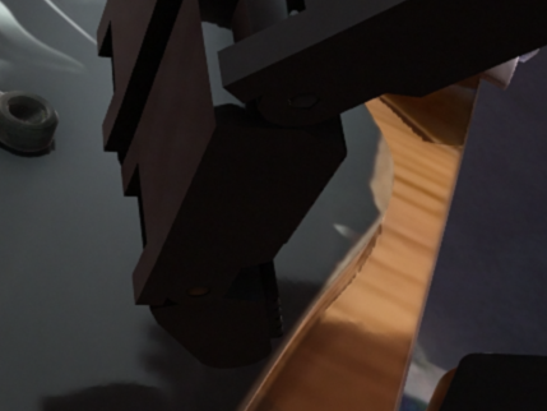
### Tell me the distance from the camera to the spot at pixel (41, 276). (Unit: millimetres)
That's 342 mm.

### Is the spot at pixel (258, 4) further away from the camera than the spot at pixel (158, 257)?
No

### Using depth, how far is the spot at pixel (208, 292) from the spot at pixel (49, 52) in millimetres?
Approximately 206 mm.

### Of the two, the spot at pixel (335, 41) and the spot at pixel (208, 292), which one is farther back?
The spot at pixel (208, 292), by depth.

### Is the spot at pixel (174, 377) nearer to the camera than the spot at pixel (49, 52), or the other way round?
The spot at pixel (174, 377) is closer to the camera.

